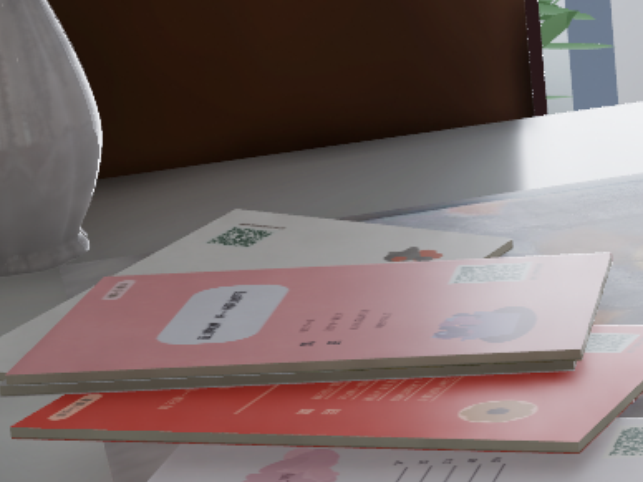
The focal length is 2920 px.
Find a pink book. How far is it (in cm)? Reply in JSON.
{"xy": [174, 322], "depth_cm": 127.0}
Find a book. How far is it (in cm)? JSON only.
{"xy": [544, 368], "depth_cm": 119.0}
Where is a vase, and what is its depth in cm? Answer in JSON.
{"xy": [10, 52], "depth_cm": 138.1}
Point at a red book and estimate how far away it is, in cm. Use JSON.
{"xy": [479, 419], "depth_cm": 112.9}
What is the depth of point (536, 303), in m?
1.262
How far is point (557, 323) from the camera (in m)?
1.226
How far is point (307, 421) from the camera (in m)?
1.141
